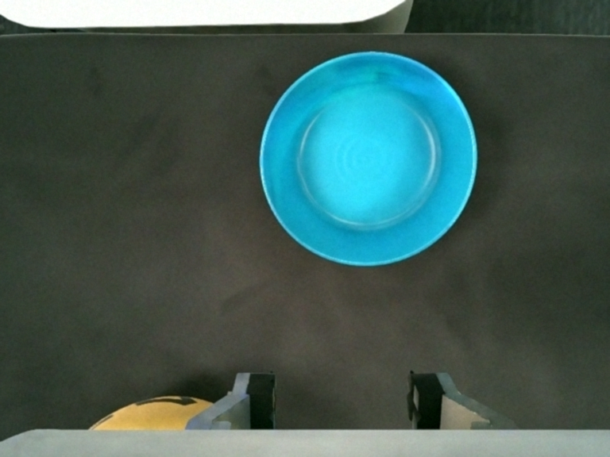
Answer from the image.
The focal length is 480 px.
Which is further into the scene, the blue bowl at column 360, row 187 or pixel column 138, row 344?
Pixel column 138, row 344.
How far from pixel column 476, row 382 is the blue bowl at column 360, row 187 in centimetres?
15.4 cm.
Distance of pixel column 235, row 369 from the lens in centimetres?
35.0 cm.
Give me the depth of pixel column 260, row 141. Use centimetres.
31.9 cm.
